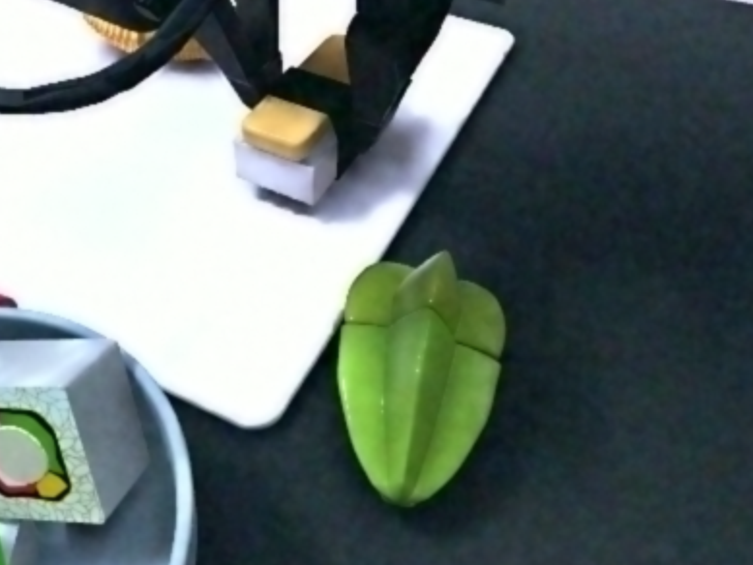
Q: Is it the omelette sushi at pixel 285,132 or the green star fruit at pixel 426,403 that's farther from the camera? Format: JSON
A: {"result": "omelette sushi"}
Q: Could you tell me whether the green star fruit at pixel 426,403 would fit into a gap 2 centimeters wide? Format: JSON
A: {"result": false}
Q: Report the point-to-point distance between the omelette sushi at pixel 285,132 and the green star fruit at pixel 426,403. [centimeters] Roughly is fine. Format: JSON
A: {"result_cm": 11}
